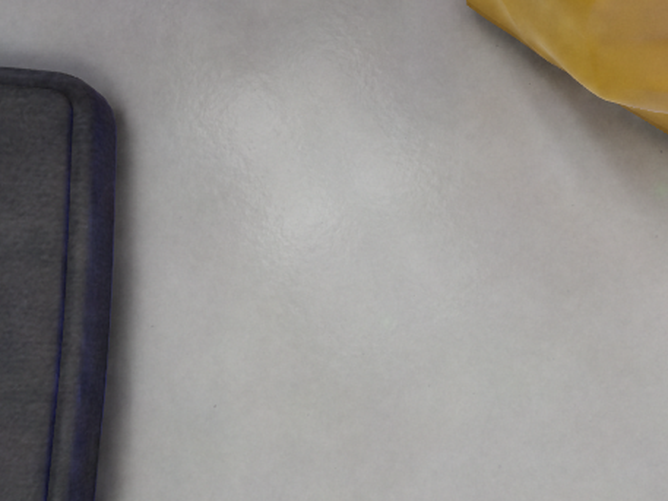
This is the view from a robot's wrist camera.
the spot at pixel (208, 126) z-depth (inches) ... 9.7
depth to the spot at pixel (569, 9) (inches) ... 5.8
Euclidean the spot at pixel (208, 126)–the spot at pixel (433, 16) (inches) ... 3.3
